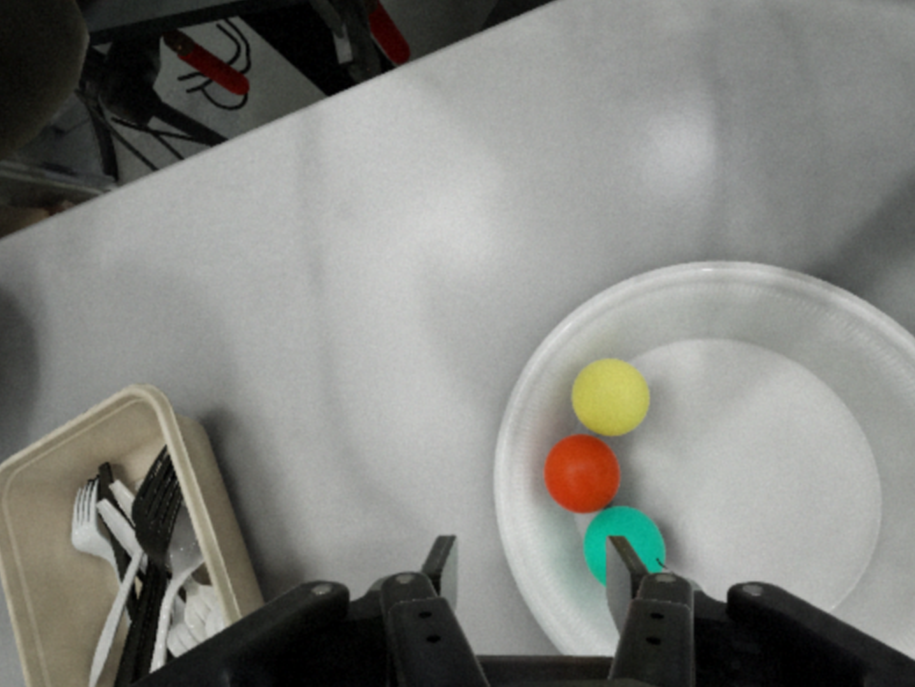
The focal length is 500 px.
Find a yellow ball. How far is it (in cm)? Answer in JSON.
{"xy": [599, 397], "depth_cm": 24.3}
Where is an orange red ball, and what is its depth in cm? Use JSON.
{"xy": [578, 475], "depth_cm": 24.2}
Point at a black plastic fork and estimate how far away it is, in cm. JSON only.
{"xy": [153, 510], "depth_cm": 30.5}
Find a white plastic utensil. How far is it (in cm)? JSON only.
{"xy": [109, 631], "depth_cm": 31.1}
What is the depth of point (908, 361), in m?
0.226
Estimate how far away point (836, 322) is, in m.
0.237
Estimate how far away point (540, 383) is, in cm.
27.0
